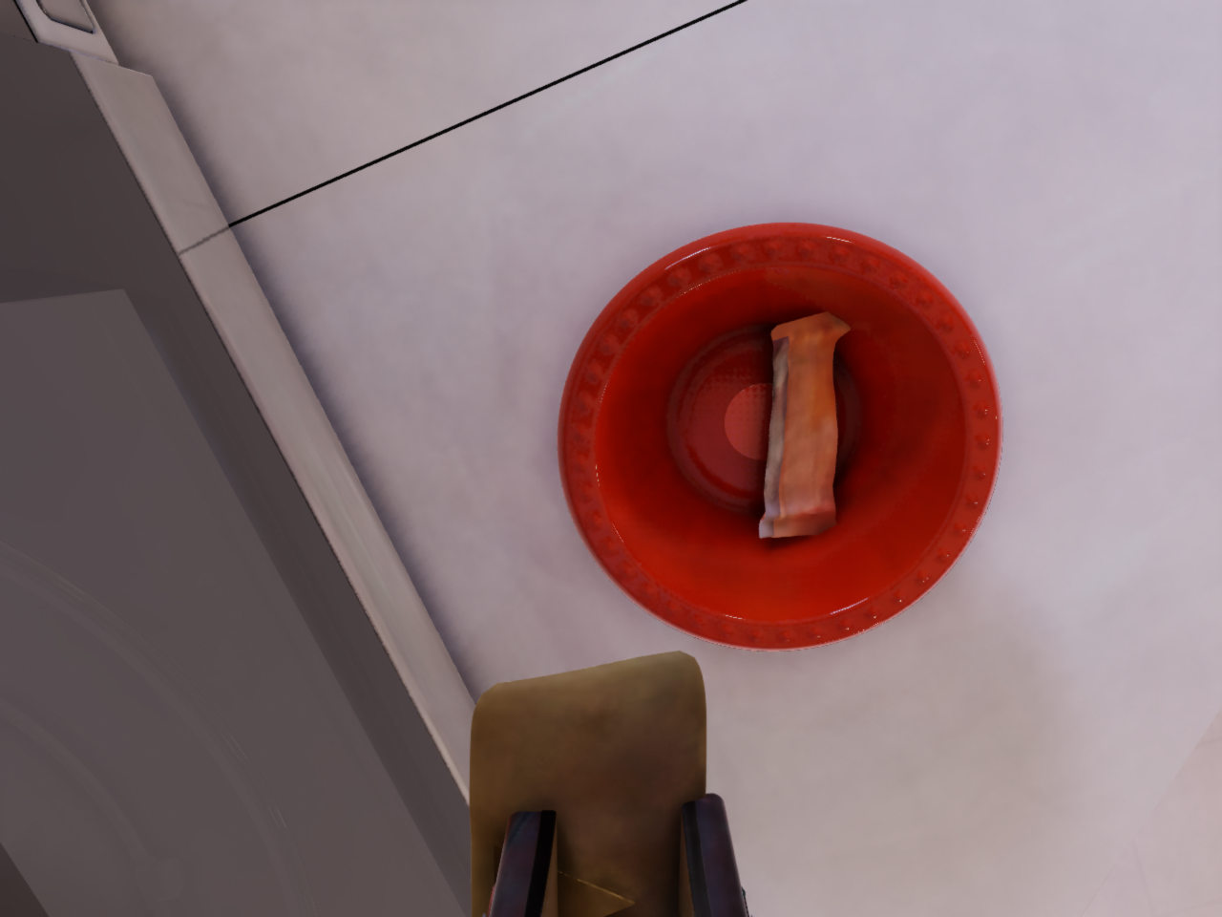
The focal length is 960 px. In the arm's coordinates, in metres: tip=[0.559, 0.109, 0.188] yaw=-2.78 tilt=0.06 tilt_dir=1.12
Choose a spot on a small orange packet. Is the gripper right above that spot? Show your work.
Small orange packet: pixel (795, 383)
Where the gripper would land: (637, 485)
Error right in the picture ≈ 0.058 m
Error up in the picture ≈ 0.036 m
Picture right, in the arm's axes = (cos(yaw), sin(yaw)) = (cos(-2.78), sin(-2.78)) = (-0.935, -0.354)
Picture up, in the arm's axes = (-sin(yaw), cos(yaw)) = (0.354, -0.935)
Move = error right × picture right + error up × picture up = 0.058 × (-0.935, -0.354) + 0.036 × (0.354, -0.935) = (-0.041, -0.054) m
Target = tip + move = (0.559, 0.109) + (-0.041, -0.054) = (0.518, 0.055) m
Length of the move = √((-0.041)² + (-0.054)²) = 0.068 m
Lined up (within 0.02 m)? 0.068 ≥ 0.02, so no
